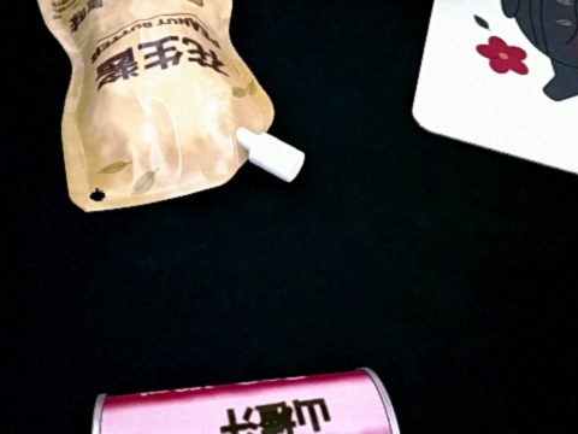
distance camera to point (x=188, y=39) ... 31 centimeters.
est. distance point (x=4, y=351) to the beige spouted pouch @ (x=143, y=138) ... 11 centimeters.
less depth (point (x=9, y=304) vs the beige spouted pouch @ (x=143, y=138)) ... Point (x=9, y=304).
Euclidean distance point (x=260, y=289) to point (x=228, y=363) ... 4 centimeters.
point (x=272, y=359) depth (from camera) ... 24 centimeters.
